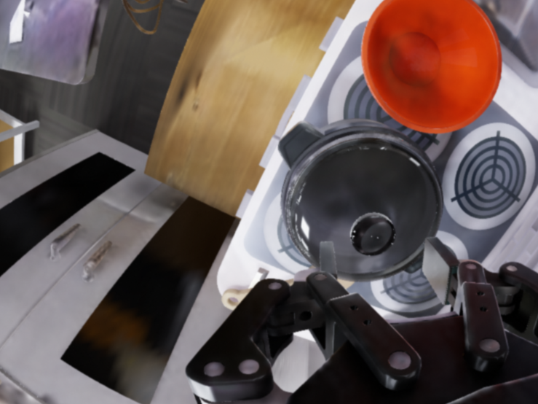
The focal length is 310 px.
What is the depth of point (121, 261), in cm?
65.2
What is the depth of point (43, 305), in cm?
42.8
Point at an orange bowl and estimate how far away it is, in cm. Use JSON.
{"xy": [427, 36], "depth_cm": 22.5}
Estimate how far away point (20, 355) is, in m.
0.315
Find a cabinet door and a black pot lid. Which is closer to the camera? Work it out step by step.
Cabinet door: at (41, 232), depth ≈ 56.3 cm
Black pot lid: at (359, 200), depth ≈ 20.1 cm
Depths: 20.1 < 56.3
Answer: black pot lid
